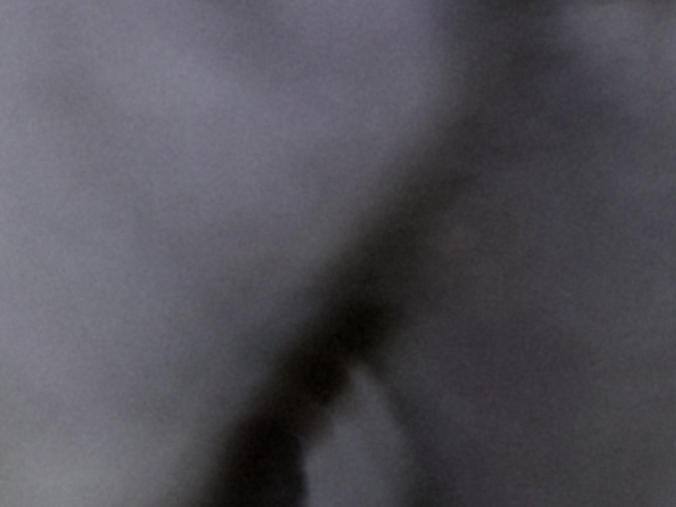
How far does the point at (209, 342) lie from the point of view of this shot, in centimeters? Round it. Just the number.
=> 4
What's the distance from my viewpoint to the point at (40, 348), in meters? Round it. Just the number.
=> 0.05
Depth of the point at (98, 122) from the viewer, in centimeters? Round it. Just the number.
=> 3
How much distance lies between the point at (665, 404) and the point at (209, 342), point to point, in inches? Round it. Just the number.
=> 1
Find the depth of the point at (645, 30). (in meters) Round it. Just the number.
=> 0.03
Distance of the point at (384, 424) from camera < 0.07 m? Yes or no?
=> yes
